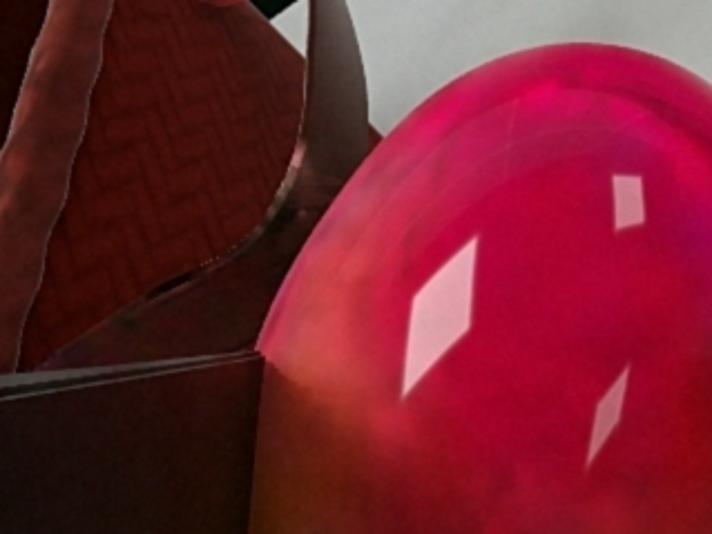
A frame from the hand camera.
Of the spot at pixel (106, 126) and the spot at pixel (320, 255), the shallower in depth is the spot at pixel (320, 255).
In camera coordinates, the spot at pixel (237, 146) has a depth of 11.1 inches.
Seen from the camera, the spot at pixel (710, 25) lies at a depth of 12.6 inches.
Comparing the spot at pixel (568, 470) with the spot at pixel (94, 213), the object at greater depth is the spot at pixel (94, 213).
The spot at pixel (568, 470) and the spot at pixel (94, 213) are 6.6 inches apart.
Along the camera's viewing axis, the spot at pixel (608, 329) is 3.1 inches out.
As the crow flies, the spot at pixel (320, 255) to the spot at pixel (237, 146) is 7.3 inches.
